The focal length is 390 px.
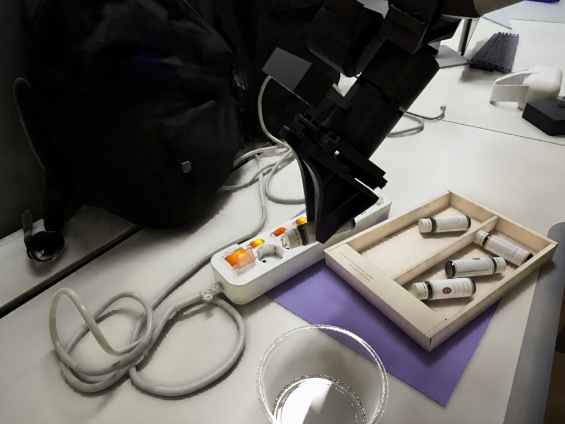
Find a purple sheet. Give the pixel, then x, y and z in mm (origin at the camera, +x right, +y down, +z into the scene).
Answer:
(303, 297), at (28, 114, 523)

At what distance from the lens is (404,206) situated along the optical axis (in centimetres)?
69.6

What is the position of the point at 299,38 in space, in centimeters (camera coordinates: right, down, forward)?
(4.0, -39.9, 89.8)

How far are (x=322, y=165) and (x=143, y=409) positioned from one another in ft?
1.016

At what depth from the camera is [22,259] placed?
1.954ft

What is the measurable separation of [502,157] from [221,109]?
0.601m

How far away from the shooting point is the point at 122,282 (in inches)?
21.82

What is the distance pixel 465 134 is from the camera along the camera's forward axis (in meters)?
0.933

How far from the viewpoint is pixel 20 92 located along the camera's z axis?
54.4cm

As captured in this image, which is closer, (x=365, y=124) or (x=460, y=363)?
(x=365, y=124)

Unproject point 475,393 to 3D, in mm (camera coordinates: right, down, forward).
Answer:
(204, 192, 412)

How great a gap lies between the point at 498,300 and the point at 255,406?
341mm

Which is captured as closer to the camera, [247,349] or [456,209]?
[247,349]

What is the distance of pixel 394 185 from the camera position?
2.468 ft

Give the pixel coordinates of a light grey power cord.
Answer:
[150, 333]

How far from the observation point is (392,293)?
487mm

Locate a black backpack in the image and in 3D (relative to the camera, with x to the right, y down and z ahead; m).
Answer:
[154,89], at (-0.191, -0.183, 0.584)

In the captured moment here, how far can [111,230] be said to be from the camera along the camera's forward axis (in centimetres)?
65.1

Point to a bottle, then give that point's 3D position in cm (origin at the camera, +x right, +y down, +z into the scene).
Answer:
[306,228], at (2.6, 1.8, 42.3)

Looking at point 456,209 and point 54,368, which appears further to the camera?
point 456,209

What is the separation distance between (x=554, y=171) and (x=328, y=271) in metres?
0.553
